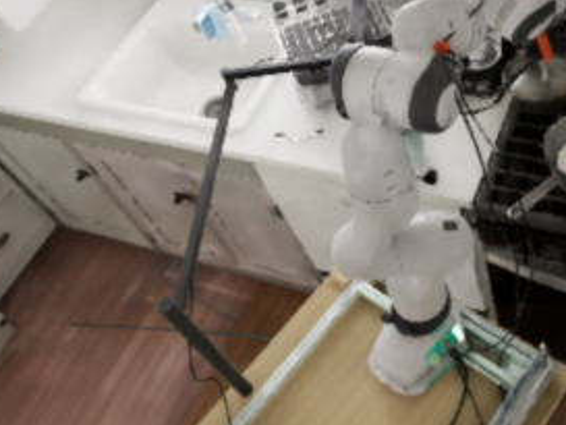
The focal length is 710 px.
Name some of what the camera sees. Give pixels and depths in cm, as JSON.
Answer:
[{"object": "base cabinet door", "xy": [164, 218], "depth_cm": 274.4}]

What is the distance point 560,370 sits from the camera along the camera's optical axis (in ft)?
4.62

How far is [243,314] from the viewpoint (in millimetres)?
2819

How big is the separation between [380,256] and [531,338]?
1.01 metres

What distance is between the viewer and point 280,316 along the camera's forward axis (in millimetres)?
2757

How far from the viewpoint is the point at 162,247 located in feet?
9.82

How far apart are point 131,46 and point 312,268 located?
945mm

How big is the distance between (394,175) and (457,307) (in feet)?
1.93

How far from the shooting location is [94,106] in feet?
7.46

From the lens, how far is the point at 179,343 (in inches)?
111.88

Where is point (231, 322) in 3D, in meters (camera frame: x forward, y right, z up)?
(2.817, -0.180, -0.412)

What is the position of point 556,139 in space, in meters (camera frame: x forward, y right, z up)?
(1.553, 0.630, 0.166)

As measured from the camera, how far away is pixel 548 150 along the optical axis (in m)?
1.53

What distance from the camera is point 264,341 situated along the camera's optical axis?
271.9 cm
